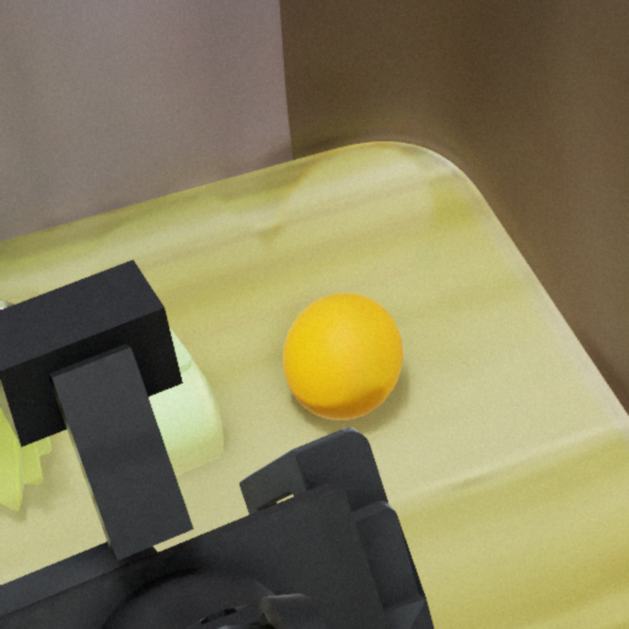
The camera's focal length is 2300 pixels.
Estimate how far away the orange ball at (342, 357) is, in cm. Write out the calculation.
Real span ≈ 4.6 cm
Edges: (342, 292), (342, 419)
Apparent span = 419 − 292 = 127 px
Depth = focal length × real span ÷ apparent span = 2300 × 4.6 ÷ 127 = 83.3 cm
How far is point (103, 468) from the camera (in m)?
0.54
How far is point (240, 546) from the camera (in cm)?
57.3
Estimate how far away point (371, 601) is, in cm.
58.7
